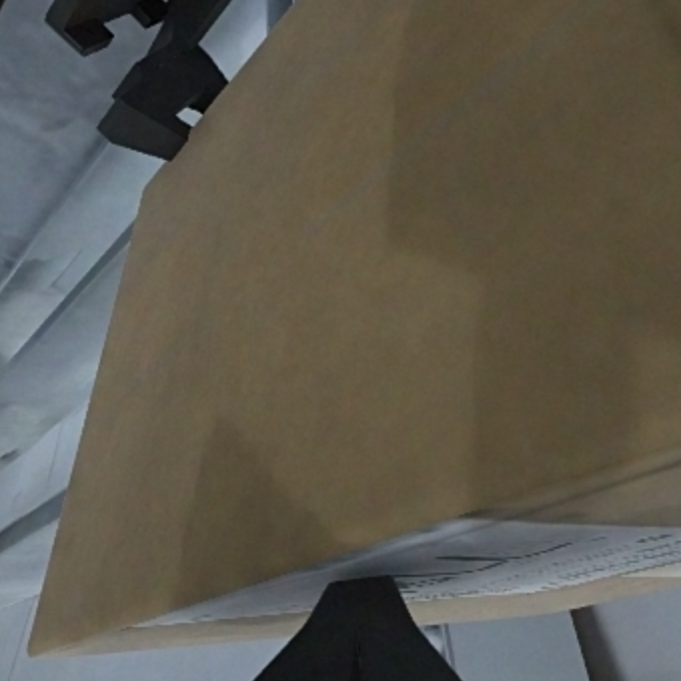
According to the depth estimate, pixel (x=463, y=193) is 71 mm from the camera.
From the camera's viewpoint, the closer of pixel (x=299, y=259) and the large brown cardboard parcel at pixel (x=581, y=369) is the large brown cardboard parcel at pixel (x=581, y=369).
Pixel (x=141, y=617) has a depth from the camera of 102 mm.
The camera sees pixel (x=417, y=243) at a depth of 75 mm.
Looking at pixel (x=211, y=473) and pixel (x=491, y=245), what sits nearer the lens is pixel (x=491, y=245).
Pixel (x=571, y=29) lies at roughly 66 mm from the camera.
